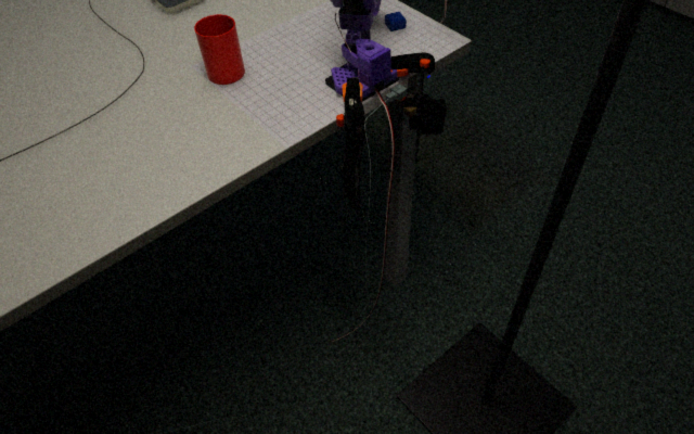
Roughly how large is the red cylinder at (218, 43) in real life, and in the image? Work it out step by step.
Actual size: about 11.5 cm
Opposite edges: (211, 15), (229, 84)
Apparent size = sqrt((229 - 211)^2 + (84 - 15)^2) = 71 px
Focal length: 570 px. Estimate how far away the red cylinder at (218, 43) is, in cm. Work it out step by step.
Depth = focal length * actual size / apparent size = 570 * 11.5 / 71 = 92.3 cm
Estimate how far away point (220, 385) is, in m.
1.412
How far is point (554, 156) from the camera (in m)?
1.873
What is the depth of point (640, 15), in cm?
57.1
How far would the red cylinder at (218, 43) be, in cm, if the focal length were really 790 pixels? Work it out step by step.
Depth = focal length * actual size / apparent size = 790 * 11.5 / 71 = 128.0 cm
